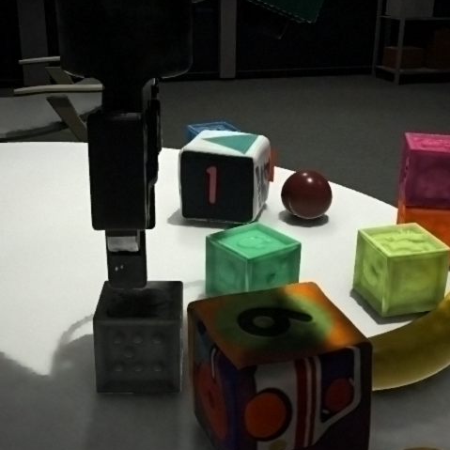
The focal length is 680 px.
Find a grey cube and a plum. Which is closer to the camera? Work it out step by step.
Grey cube: at (142, 321), depth: about 41.9 cm
Plum: at (302, 185), depth: about 69.7 cm
Comparison: 41.9 < 69.7
Closer: grey cube
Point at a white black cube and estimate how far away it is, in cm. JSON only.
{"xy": [236, 190], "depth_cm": 68.4}
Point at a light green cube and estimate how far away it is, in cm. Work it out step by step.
Location: (382, 259)
Endpoints: (354, 265), (448, 274)
Size in pixels = sqrt((448 - 354)^2 + (274 - 265)^2) = 94 px
Actual size: about 7.4 cm
Distance = focal length * actual size / size in pixels = 680 * 7.4 / 94 = 53.5 cm
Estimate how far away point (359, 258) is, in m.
0.561
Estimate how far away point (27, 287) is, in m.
0.576
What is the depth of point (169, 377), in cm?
43.6
